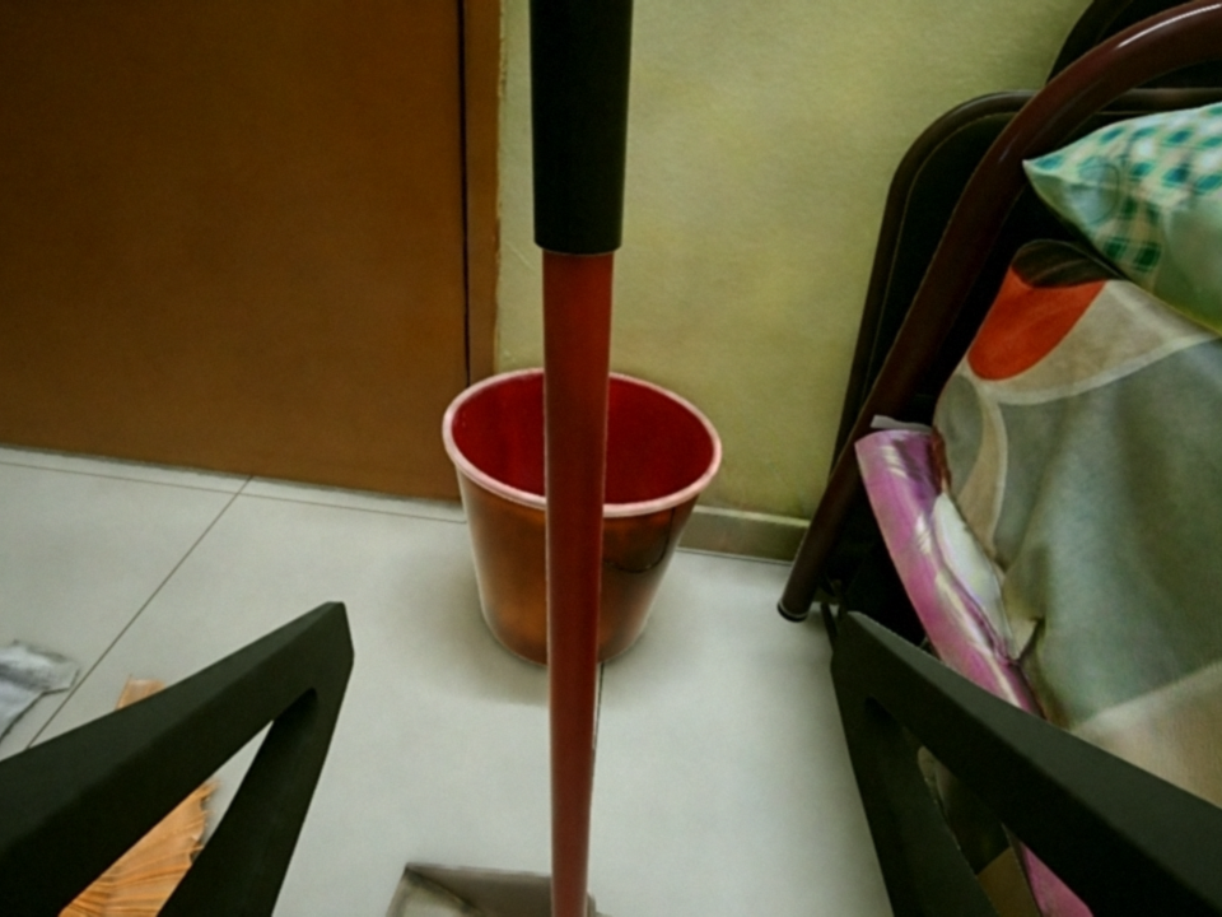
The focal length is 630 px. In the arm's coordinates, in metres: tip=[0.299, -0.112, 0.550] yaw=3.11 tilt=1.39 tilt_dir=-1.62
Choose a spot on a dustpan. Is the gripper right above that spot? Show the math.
Dustpan: at (598, 82)
Going straight down, the gripper lands: below the picture
Gap right in the picture ≈ -0.010 m
Gap up in the picture ≈ 0.083 m
Picture right, in the arm's axes = (cos(yaw), sin(yaw)) = (cos(3.11), sin(3.11)) = (-1.000, 0.032)
Picture up, in the arm's axes = (-sin(yaw), cos(yaw)) = (-0.032, -1.000)
Move = gap right × picture right + gap up × picture up = -0.010 × (-1.000, 0.032) + 0.083 × (-0.032, -1.000) = (0.007, -0.083) m
Goal = tip + move = (0.299, -0.112) + (0.007, -0.083) = (0.306, -0.195) m
Distance to move = √(0.007² + (-0.083)²) = 0.083 m
Lined up (within 0.02 m)? 0.083 ≥ 0.02, so no
